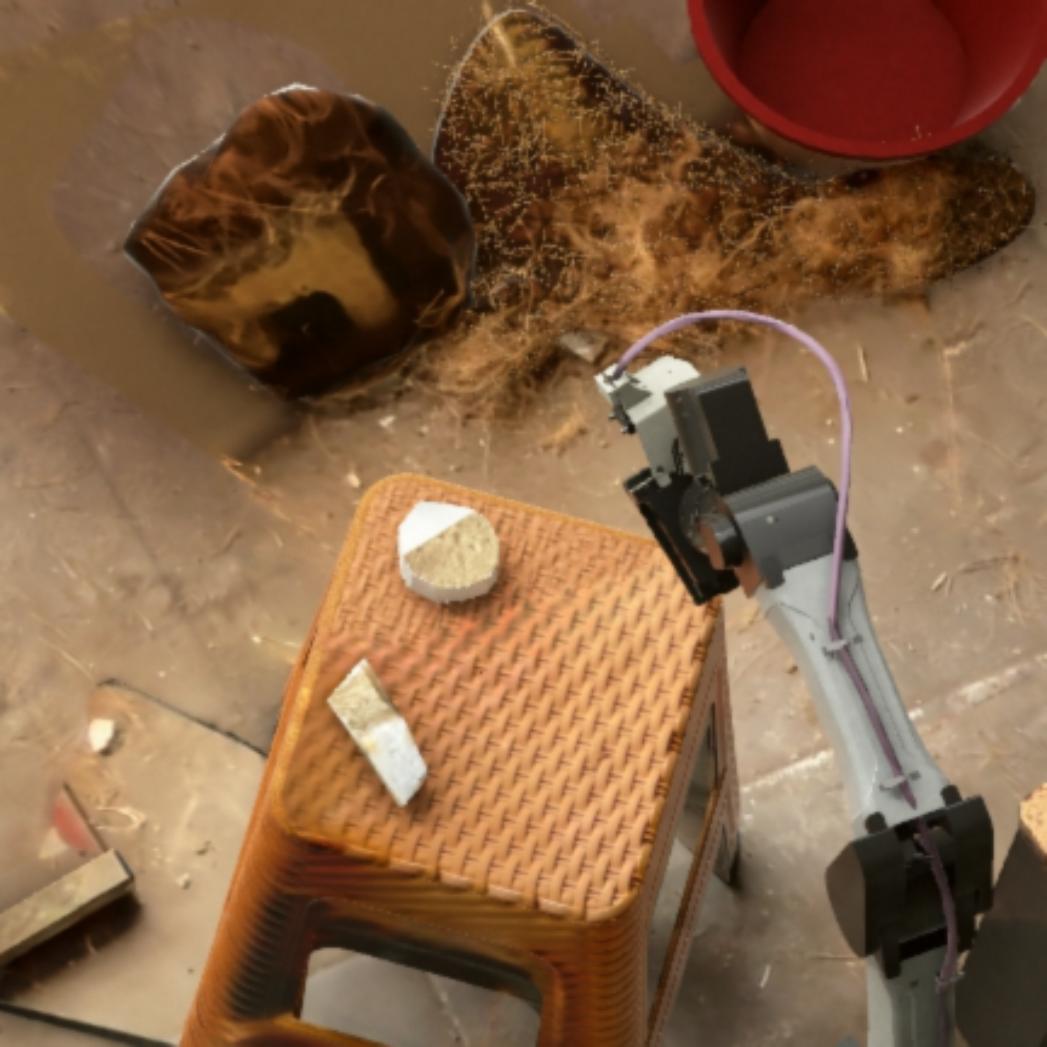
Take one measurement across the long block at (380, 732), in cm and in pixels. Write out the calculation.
True span ≈ 9.6 cm
Edge pixels: (346, 680), (419, 789)
Span in the image = √((419 - 346)² + (789 - 680)²) = 131 px
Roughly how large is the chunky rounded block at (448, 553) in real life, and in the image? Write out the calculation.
True span ≈ 7.2 cm
Edge pixels: (397, 548), (498, 558)
Span in the image = √((498 - 397)² + (558 - 548)²) = 101 px
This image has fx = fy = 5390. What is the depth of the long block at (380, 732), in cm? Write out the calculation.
Depth = focal length × true span / span in the image = 5390 × 9.6 / 131 = 395.0 cm
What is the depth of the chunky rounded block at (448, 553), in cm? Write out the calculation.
Depth = focal length × true span / span in the image = 5390 × 7.2 / 101 = 384.2 cm
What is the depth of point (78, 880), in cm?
433.8
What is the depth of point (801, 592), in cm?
345.7
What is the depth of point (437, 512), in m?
3.834
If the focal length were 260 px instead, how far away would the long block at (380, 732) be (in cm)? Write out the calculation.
Depth = focal length × true span / span in the image = 260 × 9.6 / 131 = 19.1 cm
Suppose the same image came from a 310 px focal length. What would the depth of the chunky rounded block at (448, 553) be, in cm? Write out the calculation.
Depth = focal length × true span / span in the image = 310 × 7.2 / 101 = 22.1 cm
